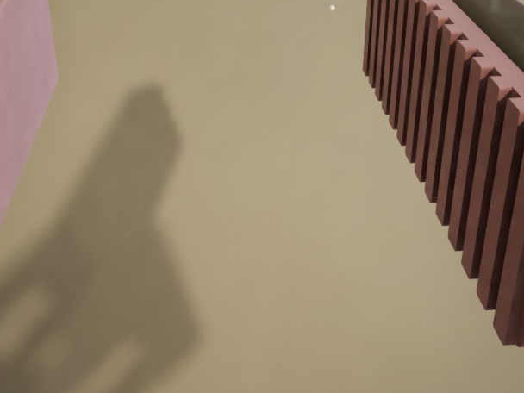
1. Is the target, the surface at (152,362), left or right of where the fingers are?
left
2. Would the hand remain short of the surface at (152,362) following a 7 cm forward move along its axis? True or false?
False.
